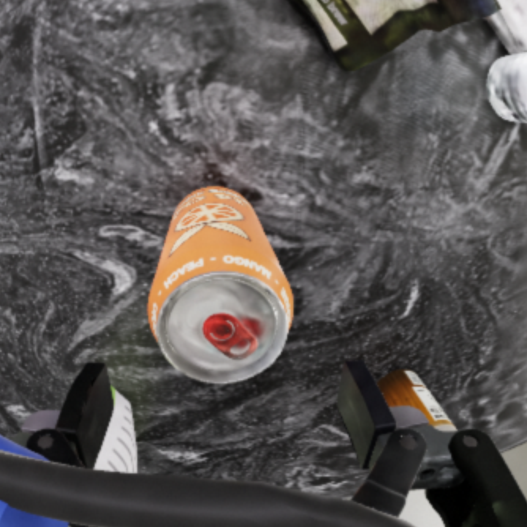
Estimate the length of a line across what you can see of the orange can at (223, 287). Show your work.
Physical size ≈ 6.1 cm
Endpoints: (158, 268), (293, 308)
Apparent size = sqrt((293 - 158)^2 + (308 - 268)^2) = 141 px
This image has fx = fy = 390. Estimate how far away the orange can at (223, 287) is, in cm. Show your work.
Depth = focal length * physical size / apparent size = 390 * 6.1 / 141 = 16.9 cm
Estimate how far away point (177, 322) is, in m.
0.157
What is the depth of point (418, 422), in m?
0.097
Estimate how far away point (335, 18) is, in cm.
23.5
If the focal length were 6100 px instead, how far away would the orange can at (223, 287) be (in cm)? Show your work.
Depth = focal length * physical size / apparent size = 6100 * 6.1 / 141 = 263.9 cm
